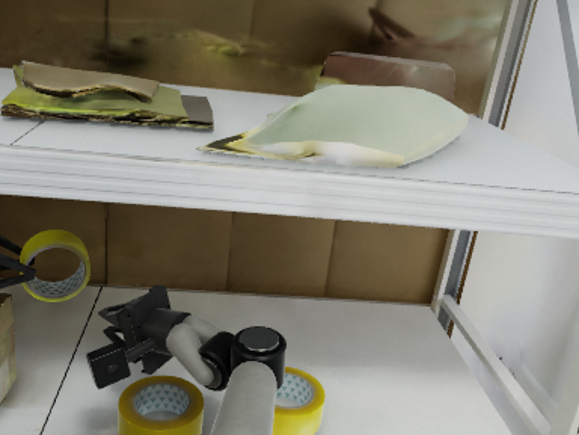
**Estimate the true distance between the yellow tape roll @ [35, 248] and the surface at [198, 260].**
~45.7 cm.

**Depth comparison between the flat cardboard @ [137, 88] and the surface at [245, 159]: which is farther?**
The flat cardboard @ [137, 88].

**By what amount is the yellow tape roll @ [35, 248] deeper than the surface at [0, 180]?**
~20.8 cm.

